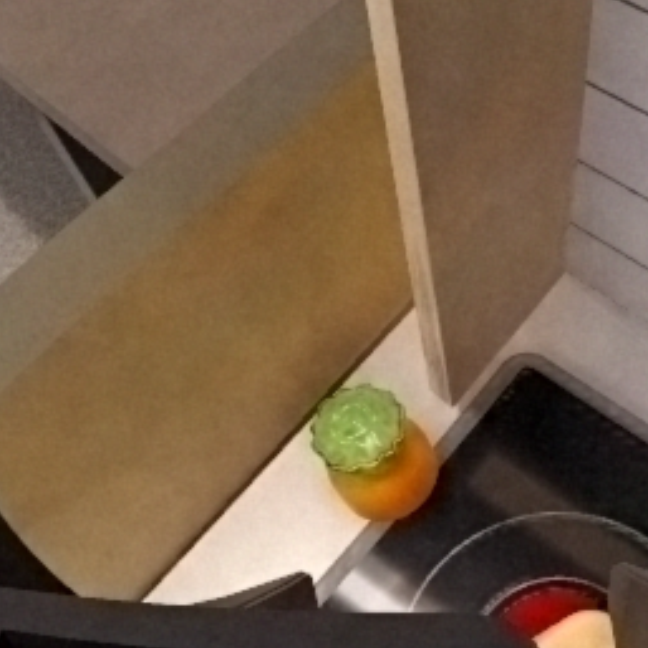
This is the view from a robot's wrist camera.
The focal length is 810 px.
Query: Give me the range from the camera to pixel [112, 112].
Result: Depth: 41.7 centimetres.
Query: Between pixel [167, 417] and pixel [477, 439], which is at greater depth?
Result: Pixel [477, 439] is further.
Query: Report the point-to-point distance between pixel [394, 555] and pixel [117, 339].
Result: Roughly 13.1 centimetres.
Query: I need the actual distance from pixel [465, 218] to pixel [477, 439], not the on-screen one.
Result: Somewhere around 10.5 centimetres.
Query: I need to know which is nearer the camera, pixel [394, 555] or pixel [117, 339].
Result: Pixel [117, 339] is in front.
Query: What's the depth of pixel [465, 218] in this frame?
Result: Estimated at 21.6 centimetres.
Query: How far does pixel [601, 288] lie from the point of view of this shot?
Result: Pixel [601, 288] sits about 31.1 centimetres away.
